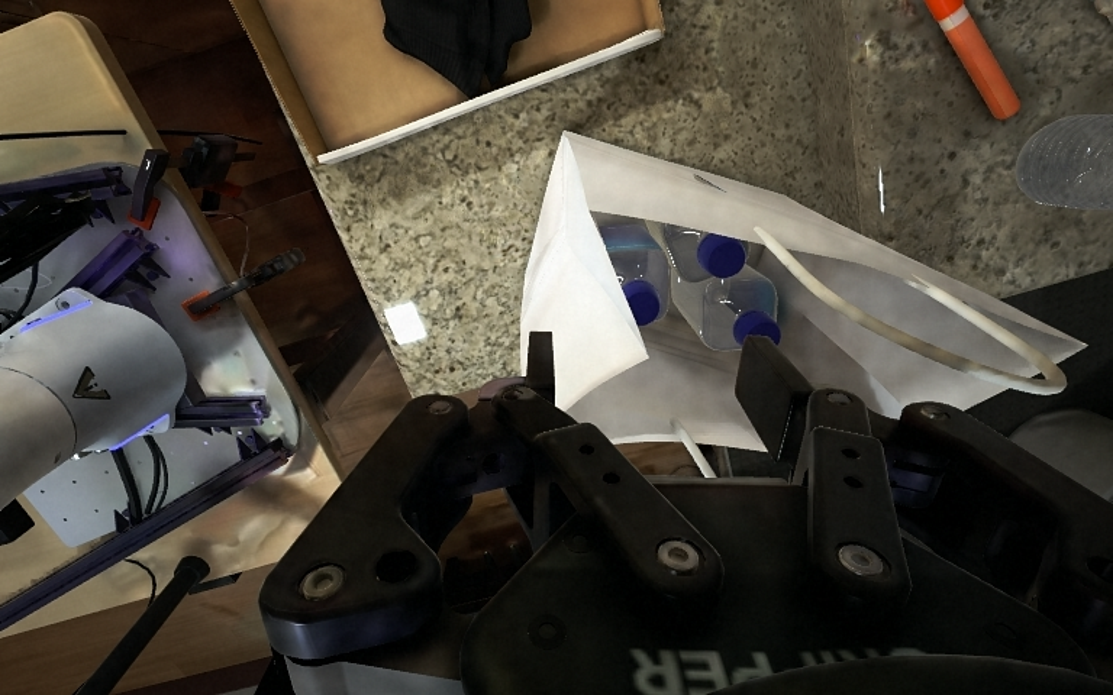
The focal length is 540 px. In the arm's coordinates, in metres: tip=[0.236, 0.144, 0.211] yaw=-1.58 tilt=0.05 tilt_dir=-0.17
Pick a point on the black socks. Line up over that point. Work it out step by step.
Black socks: at (512, 13)
Where the gripper would land: (605, 267)
Gap right in the picture: about -0.062 m
Gap up in the picture: about 0.154 m
Picture right, in the arm's axes = (cos(yaw), sin(yaw)) = (cos(-1.58), sin(-1.58)) = (-0.009, -1.000)
Picture up, in the arm's axes = (-sin(yaw), cos(yaw)) = (1.000, -0.009)
Move = gap right * picture right + gap up * picture up = -0.062 * (-0.009, -1.000) + 0.154 * (1.000, -0.009) = (0.155, 0.061) m
New position = tip + move = (0.236, 0.144) + (0.155, 0.061) = (0.391, 0.205) m
Distance to move = sqrt(0.155^2 + 0.061^2) = 0.167 m
Lined up already (within 0.02 m)? 0.167 >= 0.02, so no
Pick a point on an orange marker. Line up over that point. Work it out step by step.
Orange marker: at (986, 62)
Where the gripper would land: (605, 267)
Gap right in the picture: about 0.273 m
Gap up in the picture: about 0.120 m
Picture right, in the arm's axes = (cos(yaw), sin(yaw)) = (cos(-1.58), sin(-1.58)) = (-0.009, -1.000)
Picture up, in the arm's axes = (-sin(yaw), cos(yaw)) = (1.000, -0.009)
Move = gap right * picture right + gap up * picture up = 0.273 * (-0.009, -1.000) + 0.120 * (1.000, -0.009) = (0.118, -0.274) m
New position = tip + move = (0.236, 0.144) + (0.118, -0.274) = (0.354, -0.130) m
Distance to move = sqrt(0.118^2 + (-0.274)^2) = 0.298 m
Lined up already (within 0.02 m)? 0.298 >= 0.02, so no
